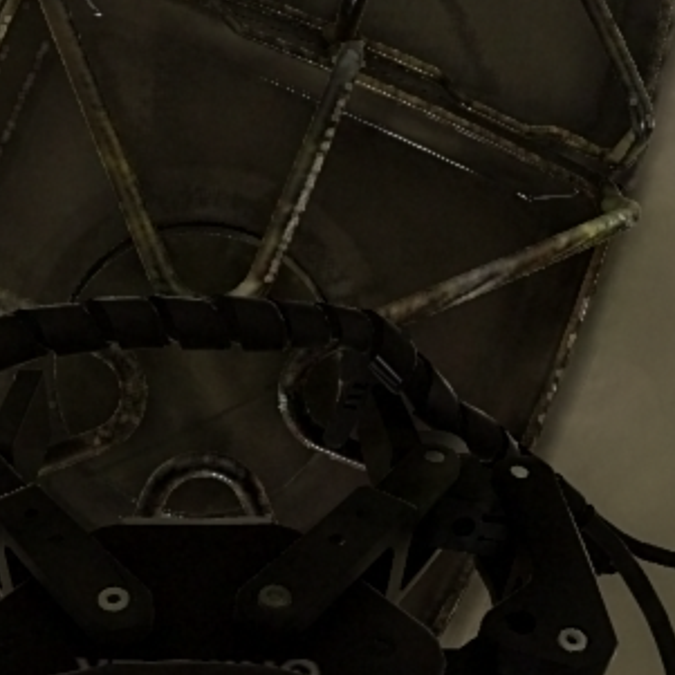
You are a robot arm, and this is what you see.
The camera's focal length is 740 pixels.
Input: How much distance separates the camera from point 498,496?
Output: 15.2 cm
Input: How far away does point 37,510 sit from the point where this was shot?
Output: 12.4 cm
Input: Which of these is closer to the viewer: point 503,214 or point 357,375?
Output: point 357,375
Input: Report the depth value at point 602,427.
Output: 24.9 cm
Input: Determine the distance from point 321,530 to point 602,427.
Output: 15.4 cm
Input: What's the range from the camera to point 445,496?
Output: 15.6 cm
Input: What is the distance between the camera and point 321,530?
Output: 12.8 cm
